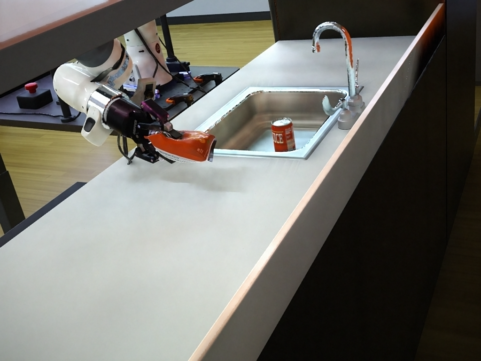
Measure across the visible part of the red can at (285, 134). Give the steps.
Real size ~ 5.5 cm
Endpoints: (273, 136), (293, 133)
Size in the image = sqrt((293 - 273)**2 + (136 - 133)**2) = 20 px
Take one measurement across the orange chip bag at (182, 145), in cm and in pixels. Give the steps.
Real size ~ 13.3 cm
Endpoints: (153, 145), (214, 147)
Size in the image = sqrt((214 - 153)**2 + (147 - 145)**2) = 61 px
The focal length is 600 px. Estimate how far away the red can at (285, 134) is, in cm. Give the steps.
Distance from the camera = focal length * real size / size in the image = 600 * 5.5 / 20 = 165.0 cm
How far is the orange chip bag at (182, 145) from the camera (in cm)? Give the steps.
Distance from the camera = focal length * real size / size in the image = 600 * 13.3 / 61 = 130.8 cm
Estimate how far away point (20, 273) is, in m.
1.086
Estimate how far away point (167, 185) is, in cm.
131.9
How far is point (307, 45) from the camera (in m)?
2.192
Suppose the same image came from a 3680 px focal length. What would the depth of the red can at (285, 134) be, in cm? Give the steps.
Distance from the camera = focal length * real size / size in the image = 3680 * 5.5 / 20 = 1012.0 cm
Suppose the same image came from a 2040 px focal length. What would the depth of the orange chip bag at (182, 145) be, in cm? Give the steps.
Distance from the camera = focal length * real size / size in the image = 2040 * 13.3 / 61 = 444.8 cm
